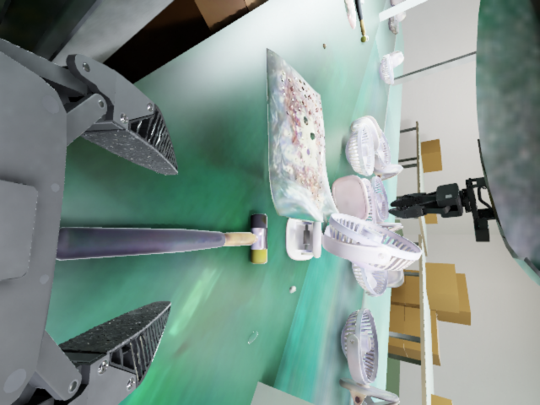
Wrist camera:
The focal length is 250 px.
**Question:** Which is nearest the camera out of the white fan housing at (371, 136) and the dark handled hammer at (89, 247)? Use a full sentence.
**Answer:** Depth-wise, of the white fan housing at (371, 136) and the dark handled hammer at (89, 247), the nearer is the dark handled hammer.

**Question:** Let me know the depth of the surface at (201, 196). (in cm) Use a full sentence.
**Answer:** The z-distance from the camera to the surface at (201, 196) is 27.5cm.

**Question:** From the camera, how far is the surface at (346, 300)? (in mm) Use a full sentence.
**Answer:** From where the picture was taken, the surface at (346, 300) is about 637mm away.

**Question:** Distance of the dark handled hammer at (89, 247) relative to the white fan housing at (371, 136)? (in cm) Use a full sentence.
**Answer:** The straight-line distance between the white fan housing at (371, 136) and the dark handled hammer at (89, 247) is 77.1cm.

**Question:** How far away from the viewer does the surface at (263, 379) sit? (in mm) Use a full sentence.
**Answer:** The range from the camera to the surface at (263, 379) is 338mm.

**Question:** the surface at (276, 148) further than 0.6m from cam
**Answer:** nope

